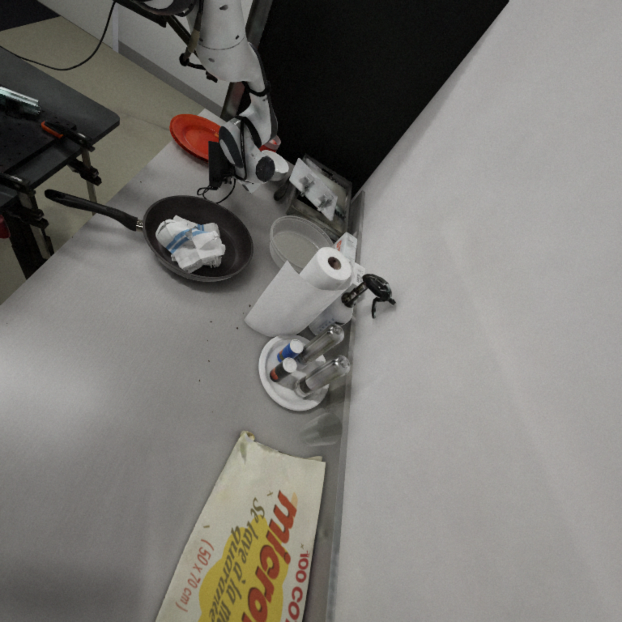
Find the distance between pixel (453, 416) and the camera.
A) 49.5 centimeters B) 71.1 centimeters
=> A
How much farther from the camera is the black spice shaker at (275, 375) than the cream printed cloth at (254, 551)?
A) 33.9 centimeters B) 9.7 centimeters C) 18.1 centimeters
=> C
depth check: pixel (282, 131) vs the white paper towel roll at (300, 301), which is farther
A) pixel (282, 131) B) the white paper towel roll at (300, 301)
=> A
Does pixel (110, 480) appear closer to the camera than pixel (112, 183) in this picture?
A) No B) Yes
=> B
